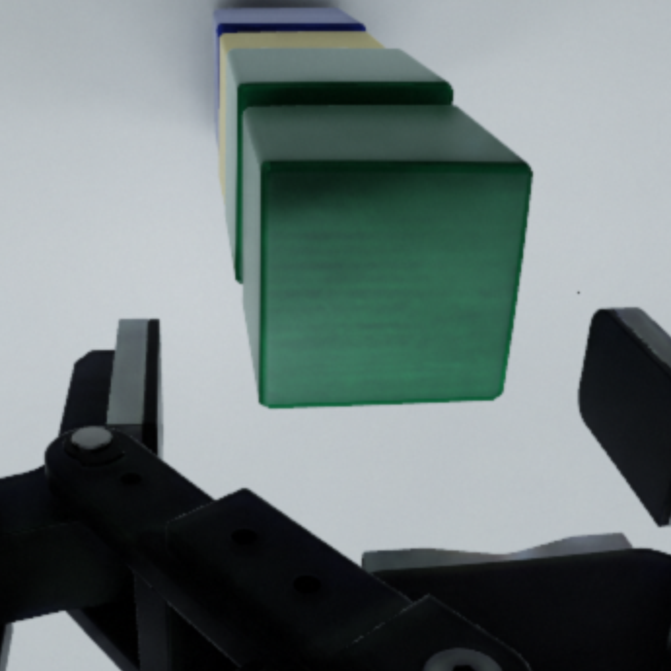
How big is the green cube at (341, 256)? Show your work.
Physical size ≈ 5.5 cm
Edge pixels: (243, 256), (522, 256)
Apparent size = 522 - 243 = 279 px
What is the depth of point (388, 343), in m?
0.172
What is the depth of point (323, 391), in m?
0.176
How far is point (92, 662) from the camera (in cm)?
47.7
